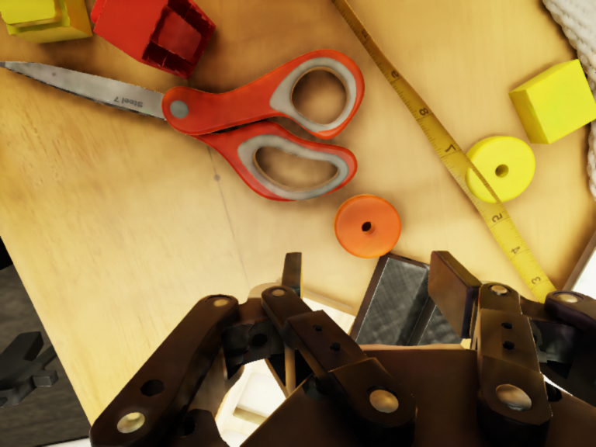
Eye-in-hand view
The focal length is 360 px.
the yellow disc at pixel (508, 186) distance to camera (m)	0.20
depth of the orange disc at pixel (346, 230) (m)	0.21
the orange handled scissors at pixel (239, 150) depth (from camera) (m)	0.20
